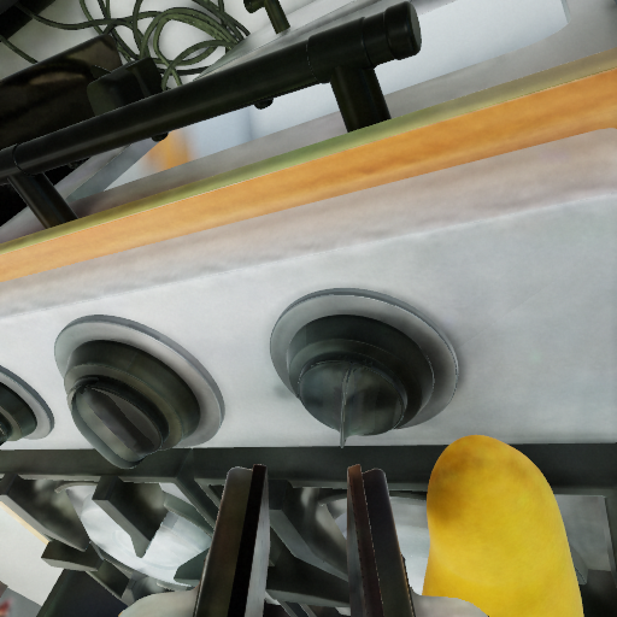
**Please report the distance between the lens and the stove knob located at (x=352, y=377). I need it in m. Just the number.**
0.120

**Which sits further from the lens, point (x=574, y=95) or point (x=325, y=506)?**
point (x=325, y=506)

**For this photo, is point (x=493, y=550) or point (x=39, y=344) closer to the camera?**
point (x=493, y=550)

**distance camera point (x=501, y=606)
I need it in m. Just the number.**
0.108

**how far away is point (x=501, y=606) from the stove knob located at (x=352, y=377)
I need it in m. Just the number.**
0.056

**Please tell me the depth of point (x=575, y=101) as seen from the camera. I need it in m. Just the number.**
0.098

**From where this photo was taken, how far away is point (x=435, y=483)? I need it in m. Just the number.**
0.100

